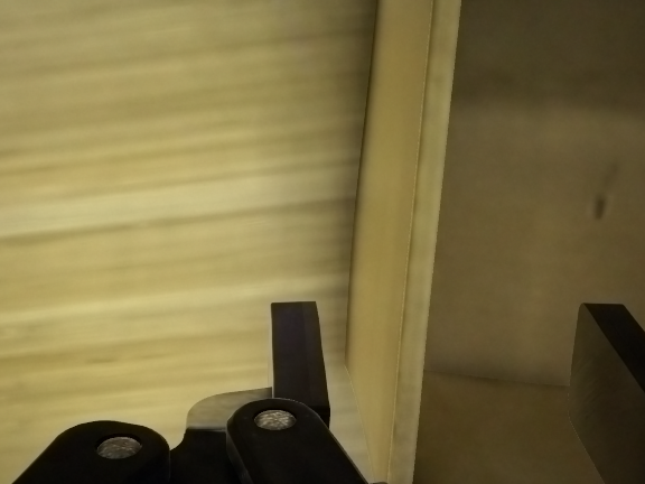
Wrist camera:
Seen from the camera, the point at (536, 38) lies at a depth of 34.5 centimetres.
The camera sees the point at (575, 99) at a depth of 34.9 centimetres.
The distance between the camera and the point at (186, 49) comes out to 34.7 centimetres.
The point at (368, 333) lies at roughly 32.7 centimetres from the camera.
